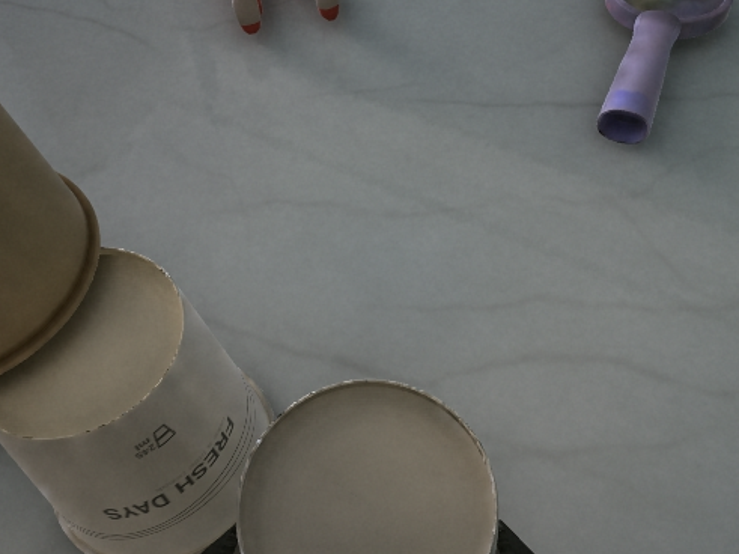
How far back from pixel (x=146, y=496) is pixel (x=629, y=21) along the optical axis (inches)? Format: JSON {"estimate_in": 6.4}
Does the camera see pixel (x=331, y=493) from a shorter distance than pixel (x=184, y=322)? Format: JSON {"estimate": true}
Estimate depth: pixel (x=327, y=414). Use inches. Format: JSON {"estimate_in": 6.1}
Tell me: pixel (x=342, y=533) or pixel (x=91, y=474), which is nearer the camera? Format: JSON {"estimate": "pixel (x=342, y=533)"}
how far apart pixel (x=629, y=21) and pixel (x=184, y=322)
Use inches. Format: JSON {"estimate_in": 11.2}
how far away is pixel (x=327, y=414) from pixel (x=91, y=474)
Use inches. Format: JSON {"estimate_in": 2.4}
